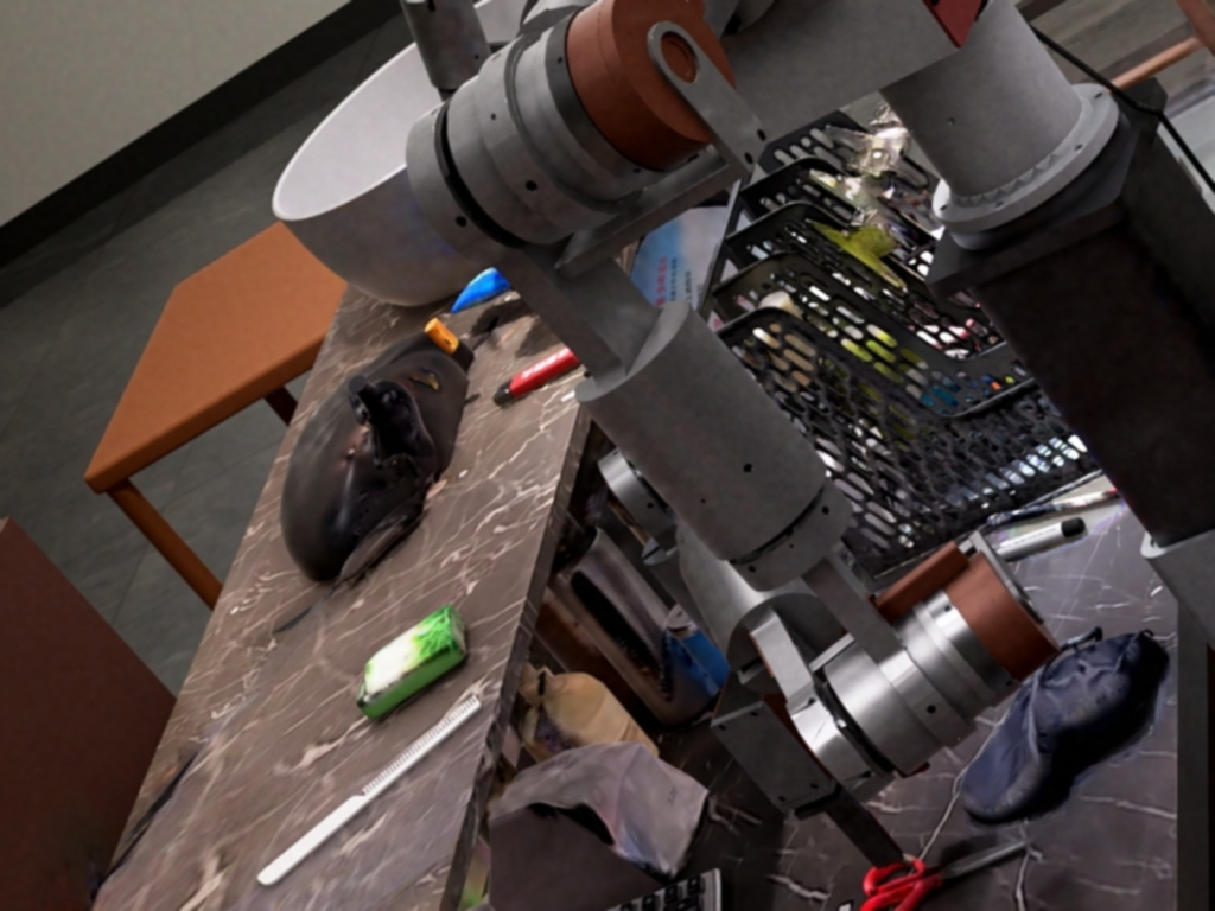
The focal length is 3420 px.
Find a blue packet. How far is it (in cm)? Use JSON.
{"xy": [491, 278], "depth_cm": 275.8}
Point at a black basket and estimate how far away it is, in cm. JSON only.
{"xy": [786, 255], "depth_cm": 270.6}
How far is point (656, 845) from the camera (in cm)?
259.7
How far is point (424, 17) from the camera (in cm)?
258.8
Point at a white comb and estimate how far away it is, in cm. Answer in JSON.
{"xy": [281, 871], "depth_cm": 222.0}
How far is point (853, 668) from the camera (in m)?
1.928
